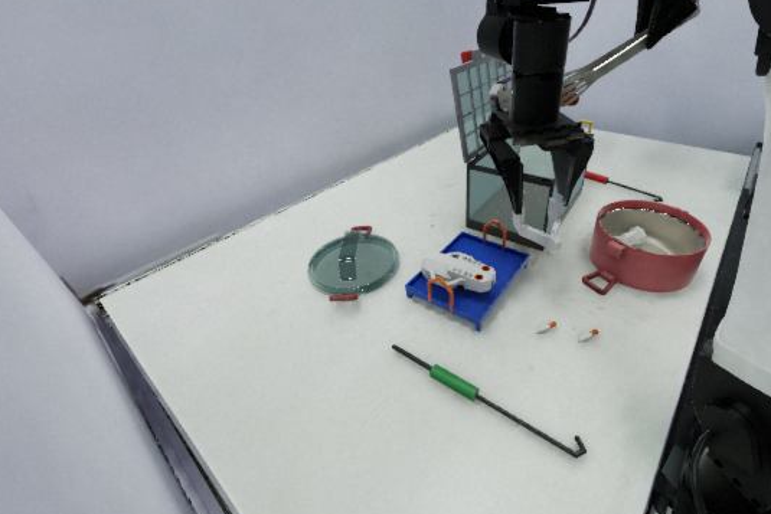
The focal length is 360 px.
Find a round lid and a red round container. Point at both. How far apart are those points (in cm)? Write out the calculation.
Round lid: at (327, 269), depth ≈ 55.9 cm
Red round container: at (665, 257), depth ≈ 47.1 cm
Gap in the image plane ≈ 46.2 cm
Depth gap = 55.9 - 47.1 = 8.8 cm
Distance = √(gap in the image plane² + depth gap²) = √(46.2² + 8.8²) = 47.0 cm
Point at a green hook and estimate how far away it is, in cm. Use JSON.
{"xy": [435, 373], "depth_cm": 40.9}
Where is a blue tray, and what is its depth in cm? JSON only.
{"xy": [496, 255], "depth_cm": 56.9}
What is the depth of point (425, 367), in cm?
42.1
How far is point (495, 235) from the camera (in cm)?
63.6
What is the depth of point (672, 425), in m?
0.363
